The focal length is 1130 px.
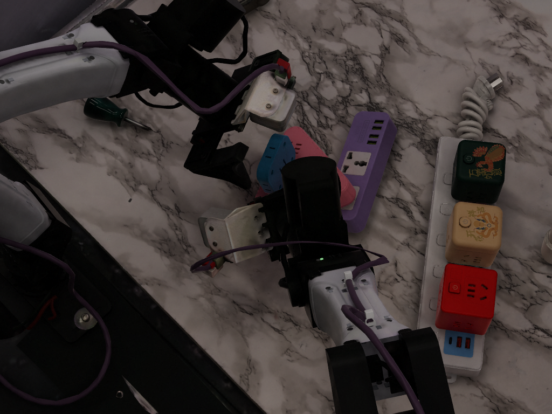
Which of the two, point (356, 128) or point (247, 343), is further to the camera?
point (356, 128)

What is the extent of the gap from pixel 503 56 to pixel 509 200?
0.709 ft

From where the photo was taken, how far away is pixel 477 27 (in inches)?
60.58

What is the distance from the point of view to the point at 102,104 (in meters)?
1.46

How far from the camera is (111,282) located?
1.40 metres

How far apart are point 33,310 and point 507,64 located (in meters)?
0.70

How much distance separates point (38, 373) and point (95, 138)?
1.056 feet

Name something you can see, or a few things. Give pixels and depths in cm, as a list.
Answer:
- dark green cube plug [488,175]: 134.0 cm
- red cube plug [462,297]: 127.4 cm
- beige cube plug [467,225]: 131.1 cm
- green screwdriver [118,115]: 146.4 cm

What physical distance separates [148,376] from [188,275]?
0.446 feet

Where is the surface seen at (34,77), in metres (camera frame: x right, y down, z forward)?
(-0.225, -0.121, 1.054)

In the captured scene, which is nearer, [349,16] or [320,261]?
[320,261]

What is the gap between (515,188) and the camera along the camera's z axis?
1431mm

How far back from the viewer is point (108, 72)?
1114 millimetres

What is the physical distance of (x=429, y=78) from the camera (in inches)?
59.24

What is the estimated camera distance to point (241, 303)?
54.02 inches

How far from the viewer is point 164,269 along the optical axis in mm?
1394

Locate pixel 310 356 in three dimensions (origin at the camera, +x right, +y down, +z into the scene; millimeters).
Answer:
(41, 178, 1341)
